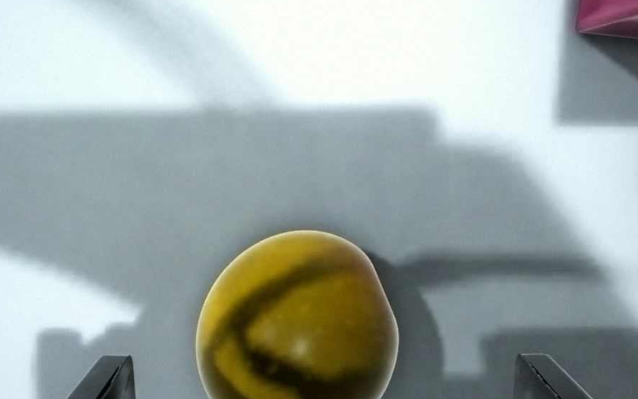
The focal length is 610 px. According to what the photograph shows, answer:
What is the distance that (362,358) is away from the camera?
0.16 meters

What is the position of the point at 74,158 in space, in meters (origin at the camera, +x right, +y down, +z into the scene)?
(-0.079, -0.013, 0.195)

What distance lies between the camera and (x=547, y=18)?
19.5 cm

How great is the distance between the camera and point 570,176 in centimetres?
20.4

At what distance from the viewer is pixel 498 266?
0.21m

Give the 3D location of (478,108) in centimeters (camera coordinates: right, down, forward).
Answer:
(5.1, -2.9, 19.9)

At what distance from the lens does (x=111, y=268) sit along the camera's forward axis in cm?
20.2

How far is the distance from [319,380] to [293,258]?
32 millimetres

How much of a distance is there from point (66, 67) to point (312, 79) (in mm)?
77

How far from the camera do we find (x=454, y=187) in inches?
7.98

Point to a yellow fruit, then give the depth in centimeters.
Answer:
(278, 364), 15.2 centimeters

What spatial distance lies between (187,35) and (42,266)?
9.0 cm

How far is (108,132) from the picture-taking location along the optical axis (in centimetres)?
19.4

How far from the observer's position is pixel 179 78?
193mm

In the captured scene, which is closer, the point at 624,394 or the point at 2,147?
the point at 2,147

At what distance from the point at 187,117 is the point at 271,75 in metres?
0.03

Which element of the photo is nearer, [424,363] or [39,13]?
[39,13]
